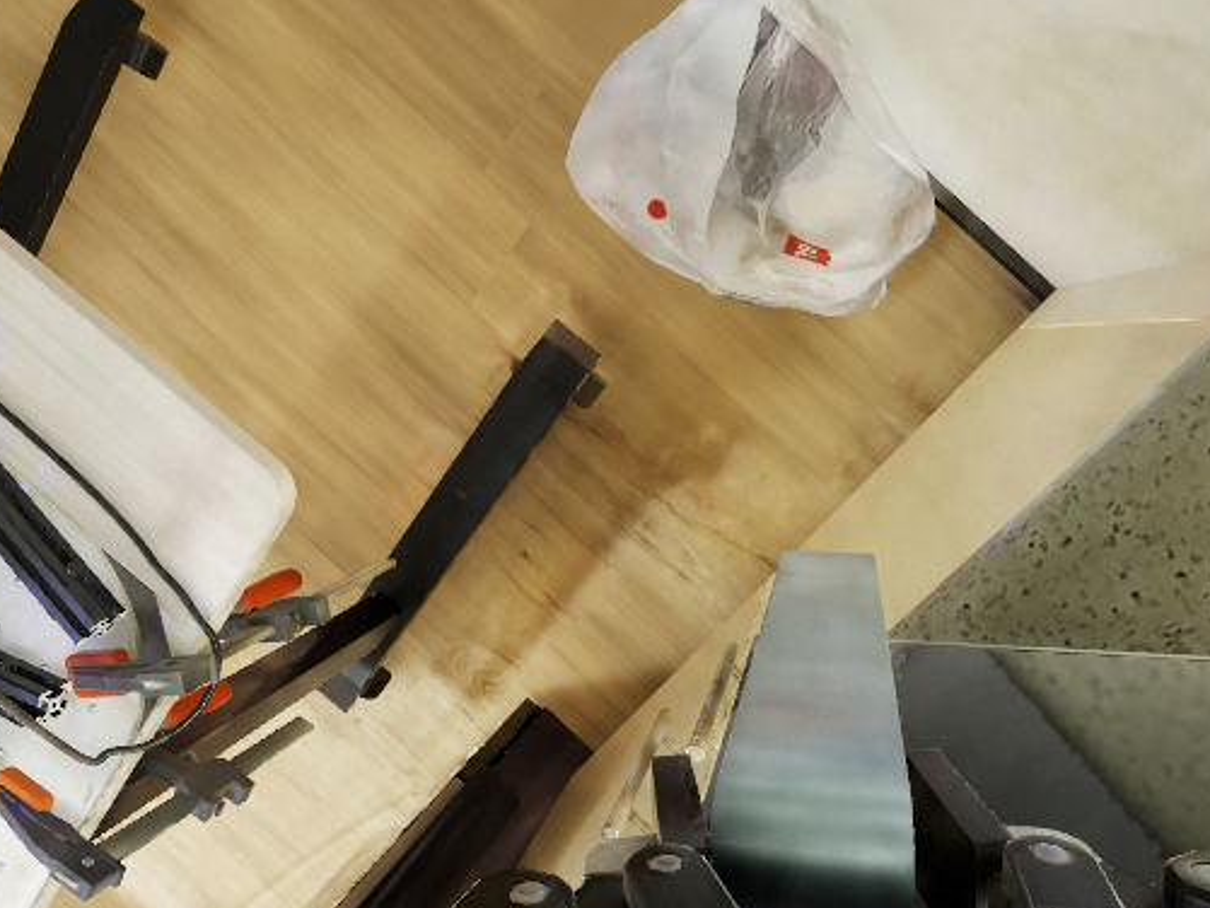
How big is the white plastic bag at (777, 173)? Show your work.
Physical size ≈ 37.2 cm
Endpoints: (640, 36), (888, 284)
Size in pixels = √((888 − 640)² + (284 − 36)²) = 351 px
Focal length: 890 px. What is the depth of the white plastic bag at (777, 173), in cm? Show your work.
Depth = focal length × physical size / size in pixels = 890 × 37.2 / 351 = 94.3 cm
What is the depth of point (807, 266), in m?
1.005
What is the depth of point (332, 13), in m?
1.214
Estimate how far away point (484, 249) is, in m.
1.242
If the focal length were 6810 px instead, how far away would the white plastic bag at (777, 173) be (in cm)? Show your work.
Depth = focal length × physical size / size in pixels = 6810 × 37.2 / 351 = 721.7 cm
